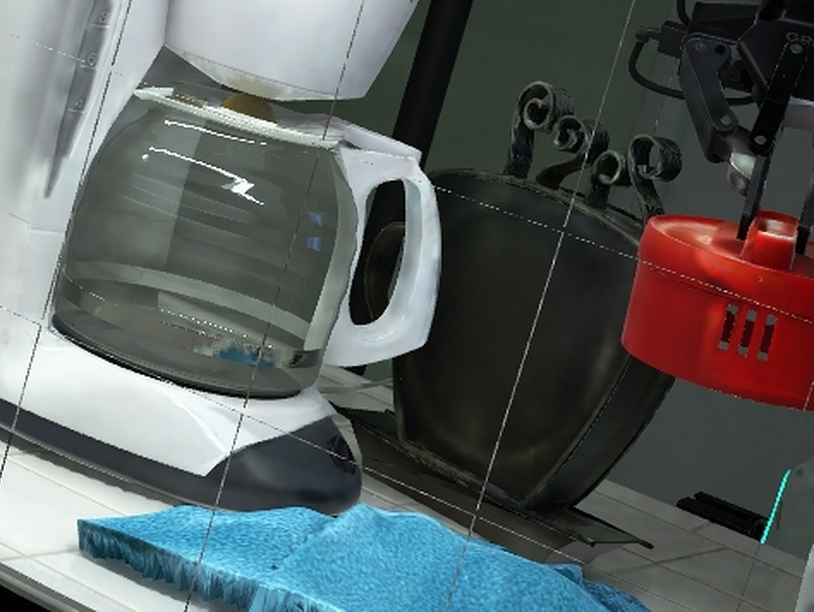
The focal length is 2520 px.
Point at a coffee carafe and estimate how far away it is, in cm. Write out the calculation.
Pixel: (203, 310)
Edge pixels: (79, 201), (437, 291)
Apparent span = sqrt((437 - 79)^2 + (291 - 201)^2) = 369 px
True span ≈ 20.4 cm
Distance from the camera = focal length * true span / apparent span = 2520 * 20.4 / 369 = 139.3 cm
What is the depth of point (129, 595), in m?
1.107
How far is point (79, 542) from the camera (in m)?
1.150
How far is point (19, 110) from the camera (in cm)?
128.4
